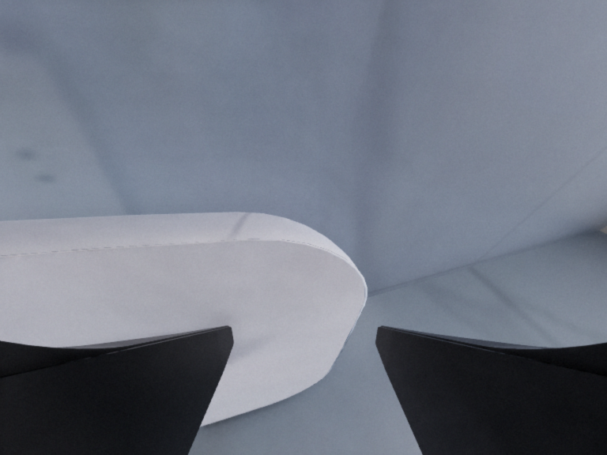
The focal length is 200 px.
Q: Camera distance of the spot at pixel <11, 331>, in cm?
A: Around 7.3 cm.
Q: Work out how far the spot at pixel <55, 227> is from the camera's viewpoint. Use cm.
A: Depth: 6.8 cm.
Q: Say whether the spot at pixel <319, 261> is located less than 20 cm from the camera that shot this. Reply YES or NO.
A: YES
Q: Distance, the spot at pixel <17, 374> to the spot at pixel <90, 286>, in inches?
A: Roughly 2.2 in.
